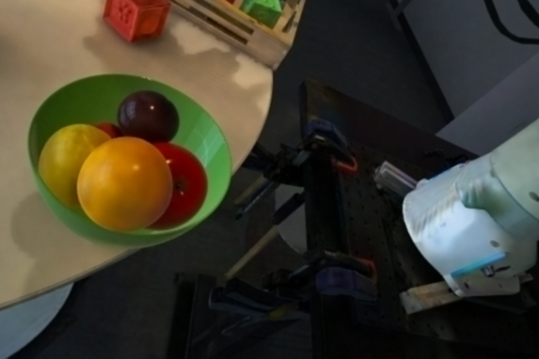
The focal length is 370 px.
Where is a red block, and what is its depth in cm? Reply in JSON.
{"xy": [143, 18], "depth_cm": 46.8}
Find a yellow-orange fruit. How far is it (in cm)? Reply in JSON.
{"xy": [136, 180], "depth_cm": 22.4}
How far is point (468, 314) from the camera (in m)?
0.527
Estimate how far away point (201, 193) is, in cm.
30.4
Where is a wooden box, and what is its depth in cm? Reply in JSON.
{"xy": [268, 44], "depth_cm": 58.4}
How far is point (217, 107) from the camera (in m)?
0.490
